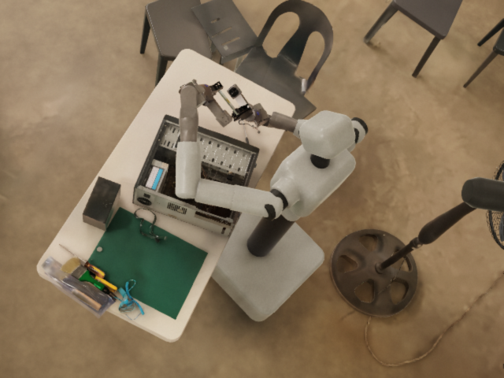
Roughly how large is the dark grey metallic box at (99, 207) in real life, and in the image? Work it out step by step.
Actual span ≈ 19.0 cm
Edge pixels: (92, 225), (111, 181)
Span in the image = √((111 − 92)² + (225 − 181)²) = 48 px
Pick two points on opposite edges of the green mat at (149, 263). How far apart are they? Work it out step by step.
Actual span ≈ 40.7 cm
Edge pixels: (100, 238), (192, 286)
Span in the image = √((192 − 100)² + (286 − 238)²) = 104 px
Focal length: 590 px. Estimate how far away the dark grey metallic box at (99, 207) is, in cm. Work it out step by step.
Distance from the camera = focal length × actual span / span in the image = 590 × 19.0 / 48 = 233.5 cm
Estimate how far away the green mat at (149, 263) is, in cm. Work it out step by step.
Distance from the camera = focal length × actual span / span in the image = 590 × 40.7 / 104 = 230.9 cm
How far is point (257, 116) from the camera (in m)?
2.48
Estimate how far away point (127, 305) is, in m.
2.25
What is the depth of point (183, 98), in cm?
200.3
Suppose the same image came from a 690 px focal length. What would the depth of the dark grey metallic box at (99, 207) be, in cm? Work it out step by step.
Distance from the camera = focal length × actual span / span in the image = 690 × 19.0 / 48 = 273.1 cm
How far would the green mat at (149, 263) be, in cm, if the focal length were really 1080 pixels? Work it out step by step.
Distance from the camera = focal length × actual span / span in the image = 1080 × 40.7 / 104 = 422.7 cm
